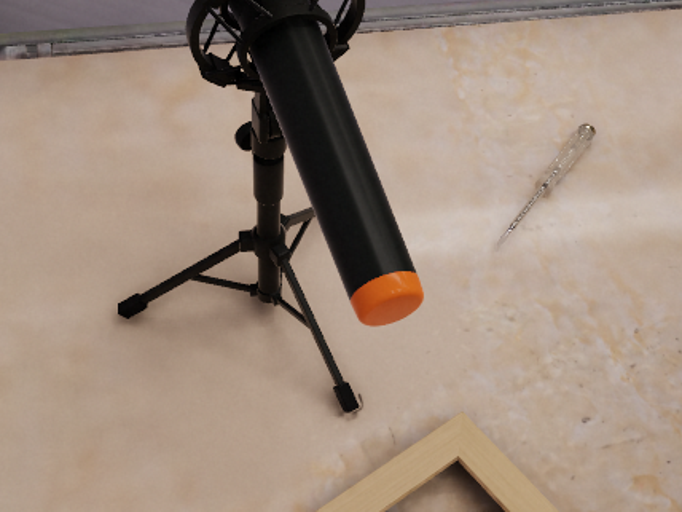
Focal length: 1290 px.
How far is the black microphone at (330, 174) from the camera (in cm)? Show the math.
Real span: about 3.4 cm
Endpoints: (304, 185), (371, 159)
Span in pixels = sqrt((371 - 304)^2 + (185 - 159)^2) = 72 px
Distance from the camera = focal length * real span / span in pixels = 1290 * 3.4 / 72 = 60.9 cm
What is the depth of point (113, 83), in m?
0.989
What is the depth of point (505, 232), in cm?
92.4
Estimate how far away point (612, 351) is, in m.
0.878
